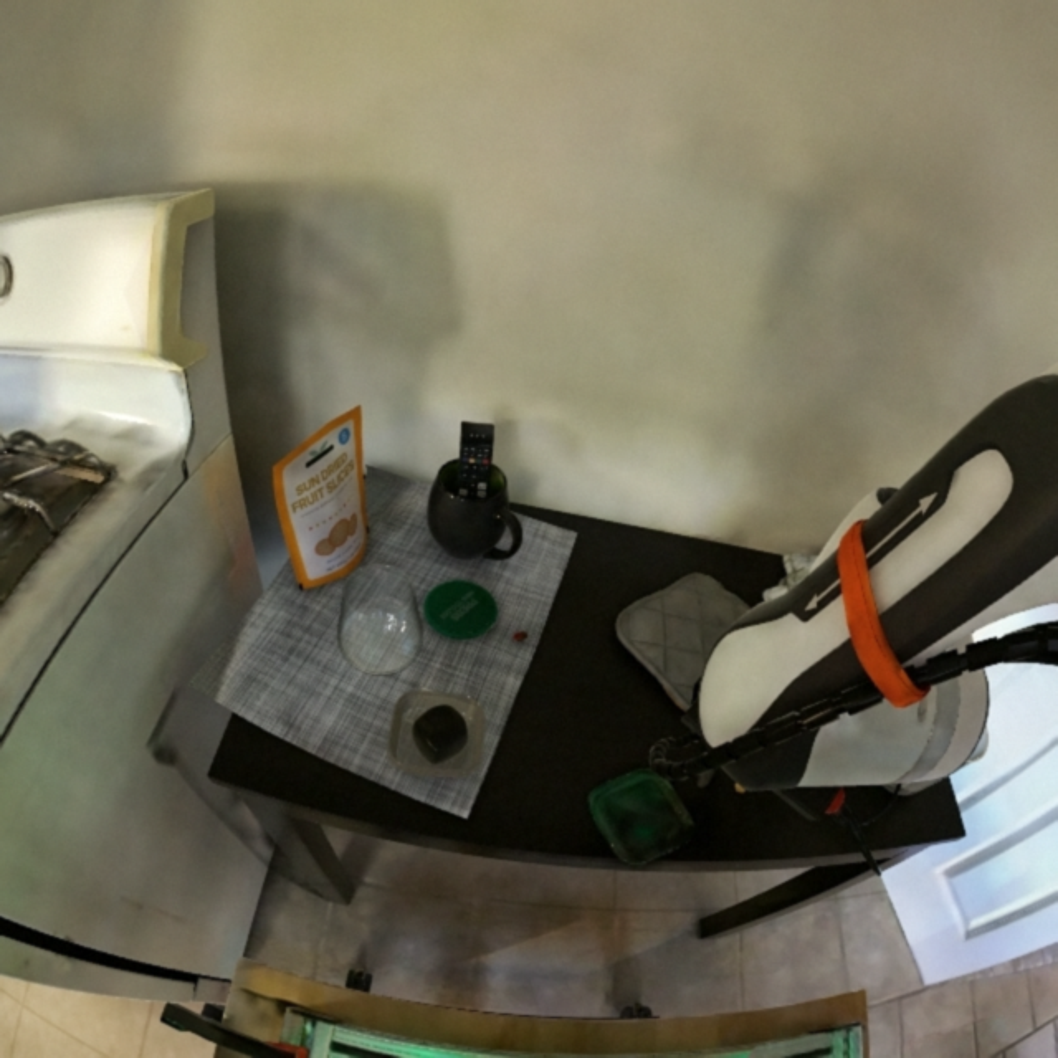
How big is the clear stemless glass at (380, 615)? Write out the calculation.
Real size ≈ 11.2 cm
Opposite edges: (380, 564), (380, 676)
Apparent size = 676 − 564 = 112 px
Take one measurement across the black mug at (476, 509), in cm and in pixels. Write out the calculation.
Real size ≈ 10.2 cm
Opposite edges: (426, 509), (508, 509)
Apparent size = 508 − 426 = 82 px
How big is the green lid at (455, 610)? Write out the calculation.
Real size ≈ 8.8 cm
Opposite edges: (423, 610), (497, 610)
Apparent size = 497 − 423 = 74 px
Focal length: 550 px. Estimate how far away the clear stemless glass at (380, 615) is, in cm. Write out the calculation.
Distance = focal length × real size / apparent size = 550 × 11.2 / 112 = 55.0 cm
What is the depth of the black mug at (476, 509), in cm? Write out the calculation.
Distance = focal length × real size / apparent size = 550 × 10.2 / 82 = 68.4 cm
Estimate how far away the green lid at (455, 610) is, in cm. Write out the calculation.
Distance = focal length × real size / apparent size = 550 × 8.8 / 74 = 65.4 cm
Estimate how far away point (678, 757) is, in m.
0.542
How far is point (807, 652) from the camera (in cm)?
20.7
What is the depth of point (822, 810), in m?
0.313
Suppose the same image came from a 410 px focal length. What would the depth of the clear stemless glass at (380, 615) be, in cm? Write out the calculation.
Distance = focal length × real size / apparent size = 410 × 11.2 / 112 = 41.0 cm
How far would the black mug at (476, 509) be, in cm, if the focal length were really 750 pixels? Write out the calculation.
Distance = focal length × real size / apparent size = 750 × 10.2 / 82 = 93.3 cm
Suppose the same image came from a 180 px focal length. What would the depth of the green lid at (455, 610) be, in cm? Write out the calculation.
Distance = focal length × real size / apparent size = 180 × 8.8 / 74 = 21.4 cm
